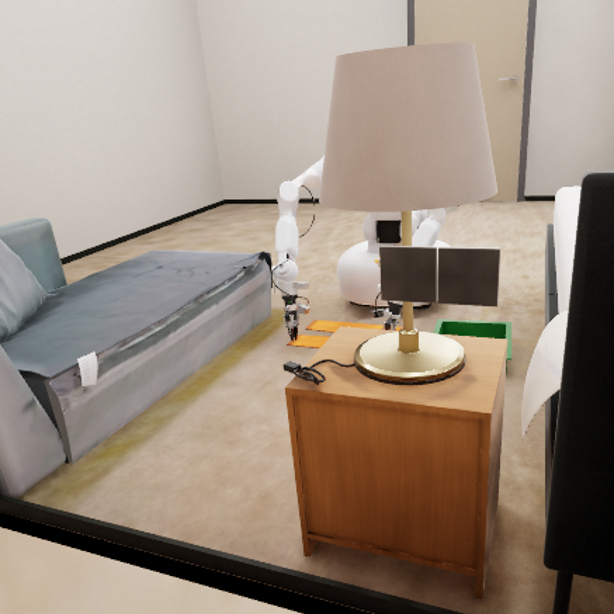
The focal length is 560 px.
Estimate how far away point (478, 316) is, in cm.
258.7
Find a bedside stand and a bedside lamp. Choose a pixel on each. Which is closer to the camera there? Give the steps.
Bedside stand: pixel (417, 464), depth ≈ 110.1 cm
Bedside lamp: pixel (410, 129), depth ≈ 90.0 cm
Depths: 90.0 < 110.1
Closer: bedside lamp
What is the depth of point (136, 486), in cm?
161.2
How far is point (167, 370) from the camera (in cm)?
209.8
